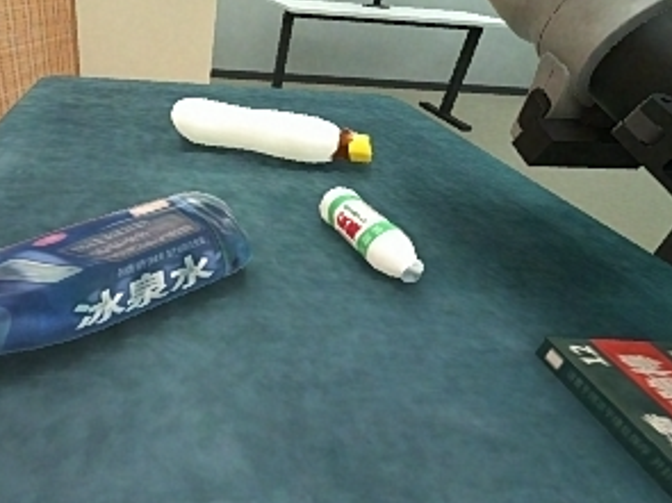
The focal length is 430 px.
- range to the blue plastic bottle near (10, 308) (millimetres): 191
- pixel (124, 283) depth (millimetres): 238
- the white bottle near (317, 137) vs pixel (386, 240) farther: white bottle near (317, 137)
